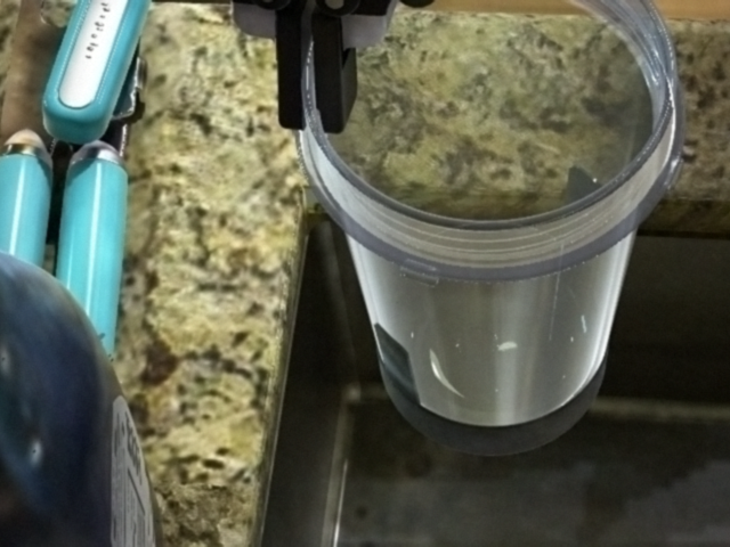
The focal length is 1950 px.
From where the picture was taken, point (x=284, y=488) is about 73 cm away.
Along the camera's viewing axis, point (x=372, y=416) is 86 cm out.
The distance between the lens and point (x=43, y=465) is 48 cm.
